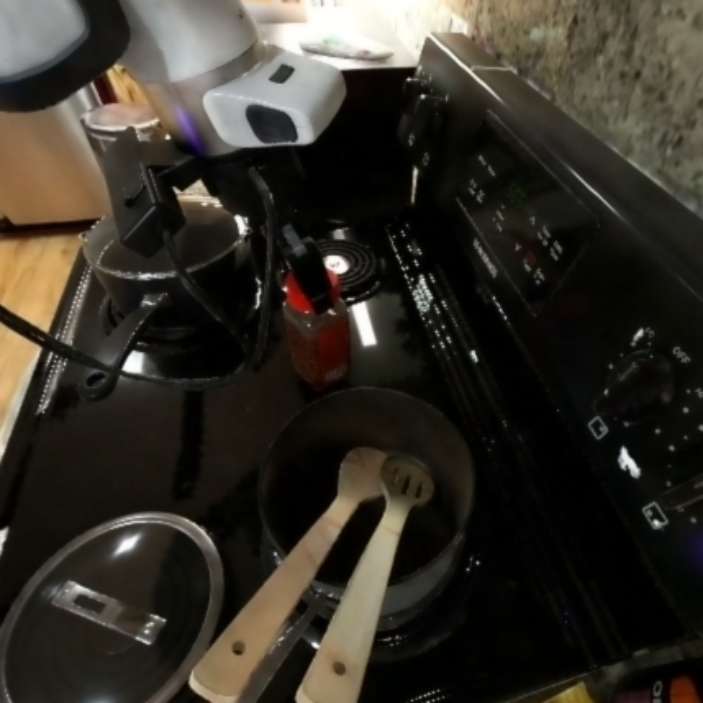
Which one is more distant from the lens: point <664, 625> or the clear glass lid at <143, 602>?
clear glass lid at <143, 602>
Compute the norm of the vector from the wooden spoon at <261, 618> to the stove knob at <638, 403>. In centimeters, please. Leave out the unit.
27
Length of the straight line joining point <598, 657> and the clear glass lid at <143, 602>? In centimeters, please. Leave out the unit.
40
